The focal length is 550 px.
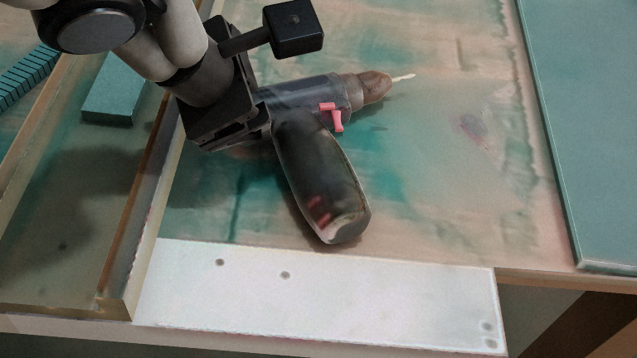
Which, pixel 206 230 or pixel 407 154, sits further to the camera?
pixel 407 154

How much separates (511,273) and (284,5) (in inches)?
12.72

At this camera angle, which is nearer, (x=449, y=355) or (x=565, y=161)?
(x=449, y=355)

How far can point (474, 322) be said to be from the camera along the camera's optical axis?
474mm

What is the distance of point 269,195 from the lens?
538 mm

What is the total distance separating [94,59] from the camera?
61.3 cm

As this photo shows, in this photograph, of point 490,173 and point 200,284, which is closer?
point 200,284

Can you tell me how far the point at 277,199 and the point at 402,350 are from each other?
18.4 cm

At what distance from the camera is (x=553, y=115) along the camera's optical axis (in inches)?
24.71

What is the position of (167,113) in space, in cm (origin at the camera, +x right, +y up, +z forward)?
(-14.9, 6.4, 53.7)

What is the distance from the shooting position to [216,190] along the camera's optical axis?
0.536 meters

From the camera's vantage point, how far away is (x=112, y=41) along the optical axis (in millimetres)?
344

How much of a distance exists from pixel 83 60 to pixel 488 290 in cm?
48.2

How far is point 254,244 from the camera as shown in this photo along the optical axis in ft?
1.646

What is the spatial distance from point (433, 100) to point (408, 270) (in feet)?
0.777

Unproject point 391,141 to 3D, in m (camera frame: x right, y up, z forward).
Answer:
(0.080, 0.041, 0.599)

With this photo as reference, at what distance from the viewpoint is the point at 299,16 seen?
1.456ft
